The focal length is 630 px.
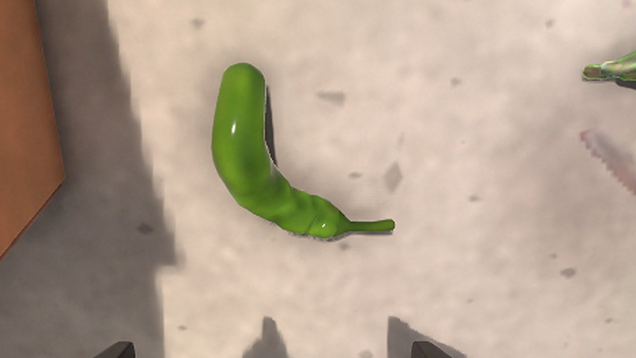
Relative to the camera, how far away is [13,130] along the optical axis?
18.1 cm

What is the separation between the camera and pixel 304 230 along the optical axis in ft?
0.721

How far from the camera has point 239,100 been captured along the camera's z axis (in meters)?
0.195

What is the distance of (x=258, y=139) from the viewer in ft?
0.645

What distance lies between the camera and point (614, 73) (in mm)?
213

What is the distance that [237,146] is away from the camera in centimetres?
19.4

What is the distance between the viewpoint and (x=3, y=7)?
176 mm

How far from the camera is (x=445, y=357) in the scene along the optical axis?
9.7 centimetres

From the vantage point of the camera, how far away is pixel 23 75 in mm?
188
